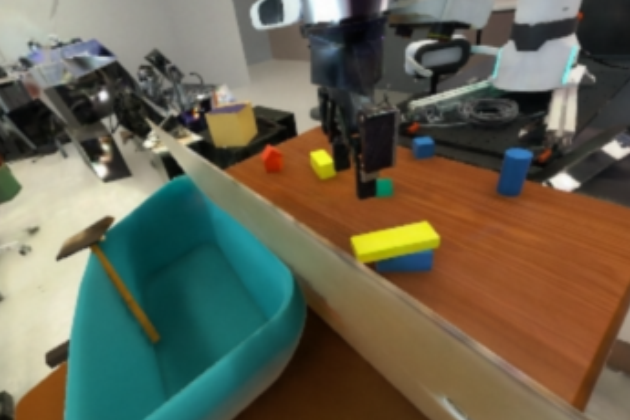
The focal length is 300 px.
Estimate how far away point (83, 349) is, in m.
0.311
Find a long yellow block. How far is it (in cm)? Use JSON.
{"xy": [408, 236], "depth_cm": 32.6}
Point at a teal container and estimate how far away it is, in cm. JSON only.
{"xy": [181, 377], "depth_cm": 41.9}
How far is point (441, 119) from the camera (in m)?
0.740
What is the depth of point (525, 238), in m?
0.354
